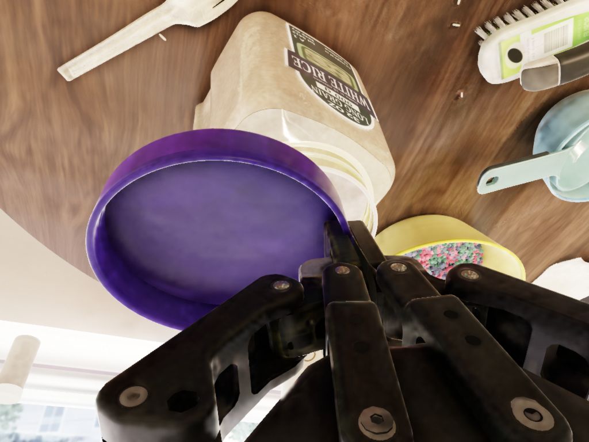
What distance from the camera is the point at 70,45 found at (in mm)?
299

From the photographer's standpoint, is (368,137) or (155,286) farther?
(368,137)

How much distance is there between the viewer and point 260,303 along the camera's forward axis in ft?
0.37

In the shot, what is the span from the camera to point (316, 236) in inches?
6.88

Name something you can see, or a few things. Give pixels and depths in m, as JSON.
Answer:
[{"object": "plastic fork", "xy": [153, 24], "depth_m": 0.290}, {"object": "white scrub brush", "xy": [515, 45], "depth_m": 0.296}]

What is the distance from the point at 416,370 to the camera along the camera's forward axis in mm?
91

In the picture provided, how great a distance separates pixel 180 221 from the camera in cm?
16.4

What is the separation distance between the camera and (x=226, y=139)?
0.14 m

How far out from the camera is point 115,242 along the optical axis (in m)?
0.17

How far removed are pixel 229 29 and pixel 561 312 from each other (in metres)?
0.27

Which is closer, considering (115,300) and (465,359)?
(465,359)

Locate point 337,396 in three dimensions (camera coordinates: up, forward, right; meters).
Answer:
(-0.031, 0.079, 0.008)

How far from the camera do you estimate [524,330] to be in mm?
120

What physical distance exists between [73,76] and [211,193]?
219 millimetres

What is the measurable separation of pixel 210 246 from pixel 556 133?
0.29 metres

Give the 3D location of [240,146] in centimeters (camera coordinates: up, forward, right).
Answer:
(2.2, 13.4, -1.6)

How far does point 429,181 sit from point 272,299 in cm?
33.1

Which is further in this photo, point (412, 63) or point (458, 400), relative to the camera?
point (412, 63)
